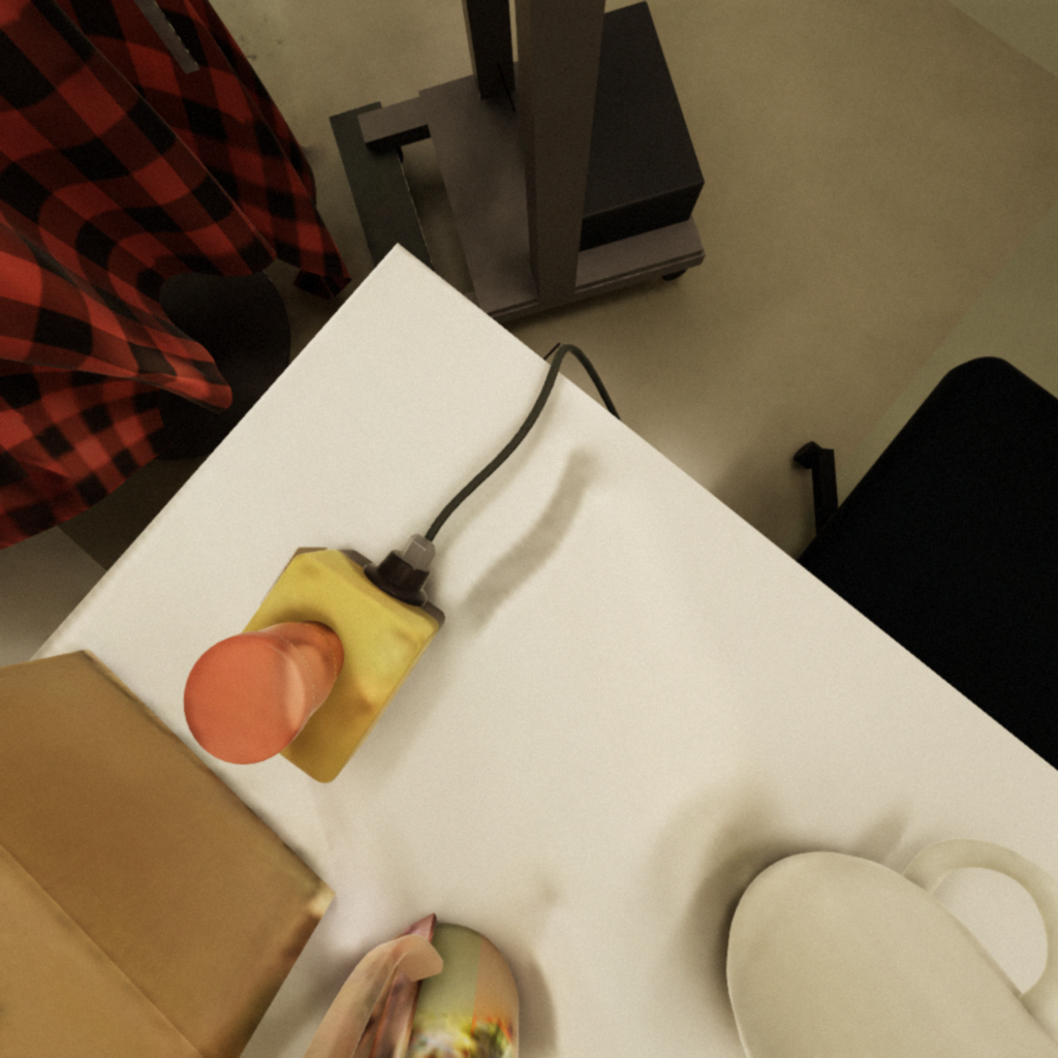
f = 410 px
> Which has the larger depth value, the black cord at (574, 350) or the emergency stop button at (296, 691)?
black cord
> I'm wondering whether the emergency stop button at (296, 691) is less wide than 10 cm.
Yes.
